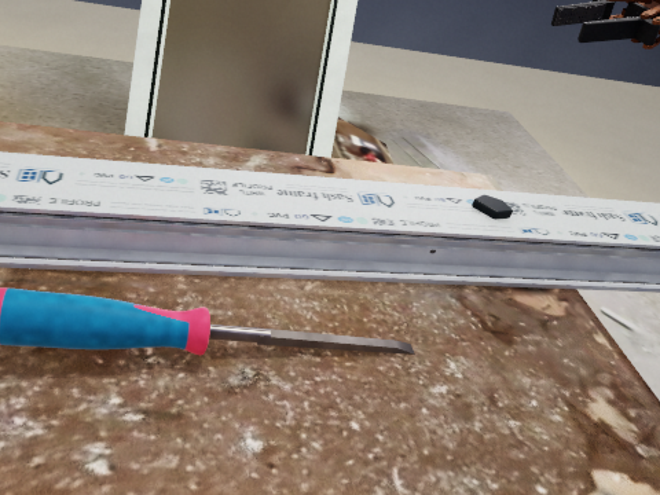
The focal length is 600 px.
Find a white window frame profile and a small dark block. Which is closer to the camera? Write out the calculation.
White window frame profile: pixel (59, 226), depth ≈ 40.4 cm
Small dark block: pixel (491, 205), depth ≈ 48.6 cm
Depths: 40.4 < 48.6
Closer to the camera: white window frame profile
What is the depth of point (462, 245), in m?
0.470
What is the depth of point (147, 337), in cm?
34.4
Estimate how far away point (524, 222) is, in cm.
49.0
